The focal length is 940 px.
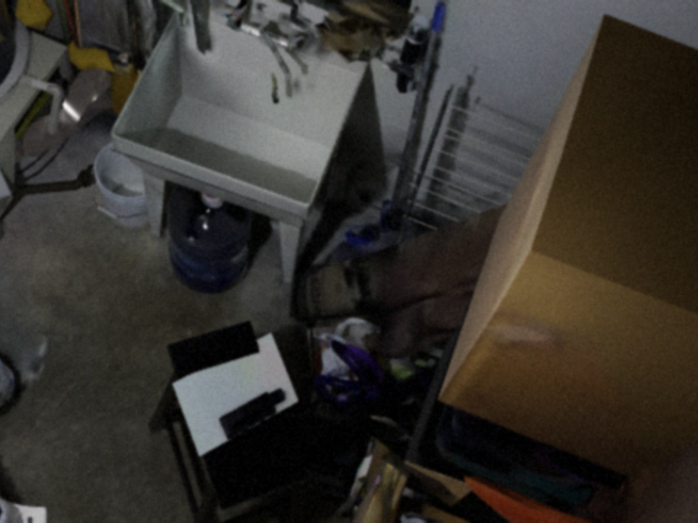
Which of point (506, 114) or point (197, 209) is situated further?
point (197, 209)

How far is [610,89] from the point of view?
1559 mm

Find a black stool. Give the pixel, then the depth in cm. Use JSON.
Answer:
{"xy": [275, 464], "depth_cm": 243.1}

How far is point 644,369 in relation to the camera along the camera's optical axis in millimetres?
1613

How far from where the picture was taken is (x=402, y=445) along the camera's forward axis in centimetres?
296.7

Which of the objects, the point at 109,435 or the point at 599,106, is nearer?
the point at 599,106

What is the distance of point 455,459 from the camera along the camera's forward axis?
7.734 feet

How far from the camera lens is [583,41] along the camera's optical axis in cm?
244.0

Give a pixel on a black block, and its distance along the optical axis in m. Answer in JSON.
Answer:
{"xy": [247, 420], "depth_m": 2.463}

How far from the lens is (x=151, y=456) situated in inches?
120.54

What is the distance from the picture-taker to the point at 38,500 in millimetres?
2954

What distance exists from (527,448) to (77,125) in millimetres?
2016

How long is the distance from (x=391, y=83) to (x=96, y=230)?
48.45 inches

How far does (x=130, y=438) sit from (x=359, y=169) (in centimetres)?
118.9

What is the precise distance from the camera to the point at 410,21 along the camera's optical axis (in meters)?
2.580

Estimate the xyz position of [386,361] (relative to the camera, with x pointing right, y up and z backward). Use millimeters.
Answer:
(122, -326, -3084)

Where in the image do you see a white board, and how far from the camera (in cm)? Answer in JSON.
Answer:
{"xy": [215, 384], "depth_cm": 250.4}

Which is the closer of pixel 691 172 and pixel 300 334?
pixel 691 172

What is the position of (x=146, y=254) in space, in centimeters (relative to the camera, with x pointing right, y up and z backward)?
(-71.8, 2.3, -336.3)

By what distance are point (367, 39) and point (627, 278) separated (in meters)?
1.414
